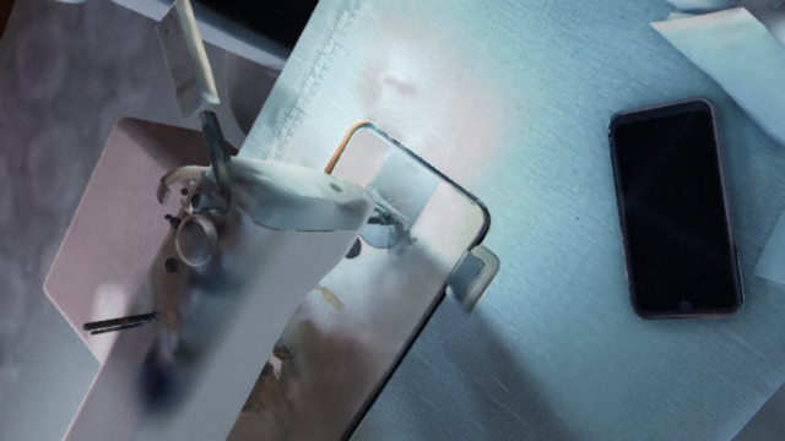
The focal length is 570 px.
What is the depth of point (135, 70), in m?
1.768
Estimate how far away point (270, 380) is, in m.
0.636
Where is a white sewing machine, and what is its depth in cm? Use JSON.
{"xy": [346, 229], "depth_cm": 42.5}
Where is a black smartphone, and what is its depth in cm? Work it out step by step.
Position in the image: (673, 279)
Edges: (658, 103), (689, 318)
Size in the image = sqrt((689 - 658)^2 + (318 - 103)^2) = 217 px
Actual size: about 16.9 cm
Distance = focal length * actual size / size in the image = 570 * 16.9 / 217 = 44.4 cm
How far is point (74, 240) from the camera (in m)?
1.183
